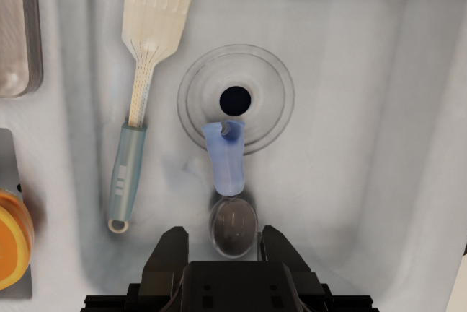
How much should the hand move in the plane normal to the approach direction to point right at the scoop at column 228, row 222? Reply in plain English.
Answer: To line the gripper up with the scoop at column 228, row 222 in its own frame, it should move 0.8 centimeters right and 2.7 centimeters down.
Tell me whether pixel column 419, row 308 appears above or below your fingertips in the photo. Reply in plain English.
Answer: In the photo, pixel column 419, row 308 is below the fingertips.
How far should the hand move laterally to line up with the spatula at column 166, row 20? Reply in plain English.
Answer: The off-center distance of the spatula from the gripper centerline is 2.8 centimeters left.
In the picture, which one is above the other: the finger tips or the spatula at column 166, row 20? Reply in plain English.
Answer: The spatula at column 166, row 20 appears above the finger tips in the picture.
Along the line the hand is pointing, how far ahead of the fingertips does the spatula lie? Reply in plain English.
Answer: Ignoring sideways offset, the spatula is ahead of the fingertips along the tool axis by 7.4 centimeters.
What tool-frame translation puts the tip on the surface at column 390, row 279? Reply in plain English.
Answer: In gripper coordinates, the offset from the fingertips to the surface at column 390, row 279 is 9.4 centimeters right, 3.7 centimeters down and 2.9 centimeters forward.
